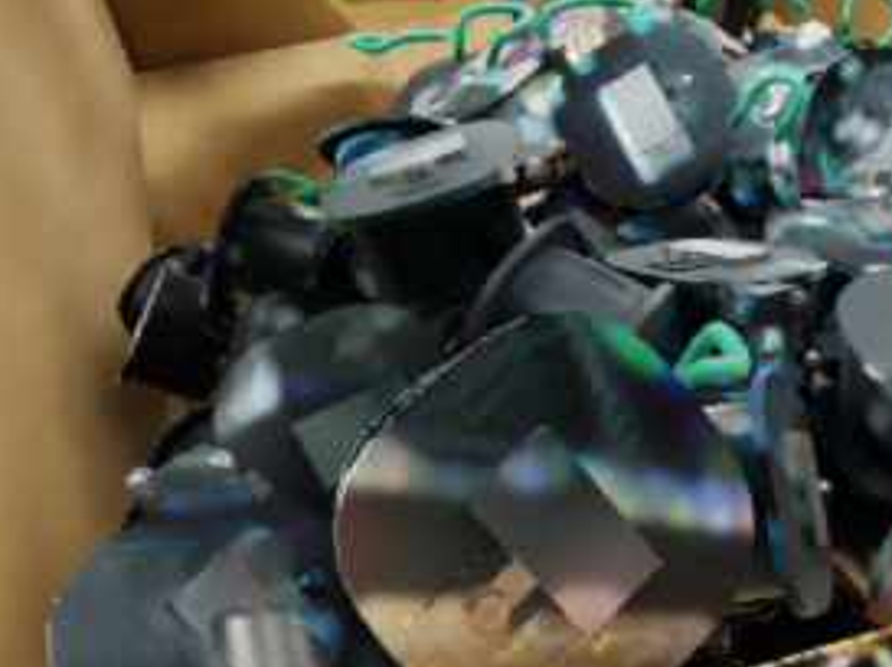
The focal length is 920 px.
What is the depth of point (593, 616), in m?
0.080
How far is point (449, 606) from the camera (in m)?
0.078
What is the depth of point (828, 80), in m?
0.174
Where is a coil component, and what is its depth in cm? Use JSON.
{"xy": [622, 116], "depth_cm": 19.0}
